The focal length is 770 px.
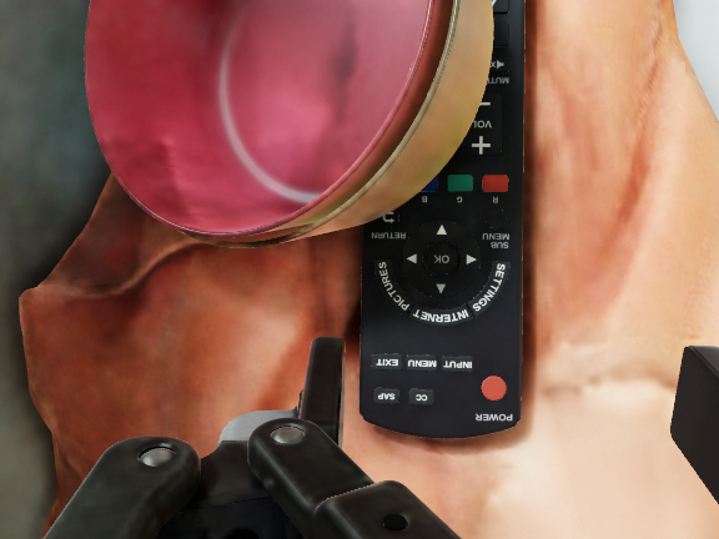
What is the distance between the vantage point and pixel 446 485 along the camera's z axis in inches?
9.60

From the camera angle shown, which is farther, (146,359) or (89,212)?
(89,212)

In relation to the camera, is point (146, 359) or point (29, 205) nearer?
point (146, 359)

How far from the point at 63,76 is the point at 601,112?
18.5cm

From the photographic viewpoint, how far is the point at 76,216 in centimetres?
27.1

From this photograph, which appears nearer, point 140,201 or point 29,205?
point 140,201

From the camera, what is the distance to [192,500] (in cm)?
10.8

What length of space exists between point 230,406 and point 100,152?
103 millimetres

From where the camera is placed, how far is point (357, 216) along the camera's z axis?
0.205 meters

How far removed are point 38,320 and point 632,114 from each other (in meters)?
0.206

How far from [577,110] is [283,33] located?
0.322ft

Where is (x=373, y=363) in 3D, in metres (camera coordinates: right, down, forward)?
(0.004, 0.029, 0.238)

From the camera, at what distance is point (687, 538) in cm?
23.2

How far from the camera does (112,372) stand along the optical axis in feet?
0.804

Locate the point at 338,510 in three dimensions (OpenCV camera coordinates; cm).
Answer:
(-0.2, 2.9, 9.1)

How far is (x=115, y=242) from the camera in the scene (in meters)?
0.260

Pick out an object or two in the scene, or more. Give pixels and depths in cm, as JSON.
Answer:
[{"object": "bowl", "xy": [373, 199], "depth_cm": 19.6}]

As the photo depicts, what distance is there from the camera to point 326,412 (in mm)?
126
